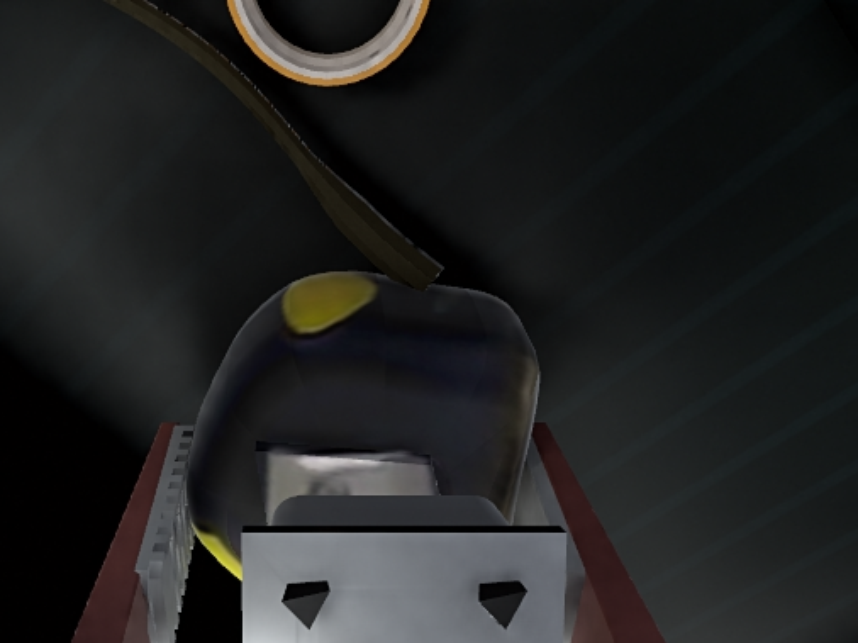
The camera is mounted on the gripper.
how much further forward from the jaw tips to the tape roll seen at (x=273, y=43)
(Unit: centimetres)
About 1.5 cm
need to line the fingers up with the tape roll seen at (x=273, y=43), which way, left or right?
Left
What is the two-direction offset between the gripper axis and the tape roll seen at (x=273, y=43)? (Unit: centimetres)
Left 1.5 cm; up 7.9 cm
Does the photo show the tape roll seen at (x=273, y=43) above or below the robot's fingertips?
Above
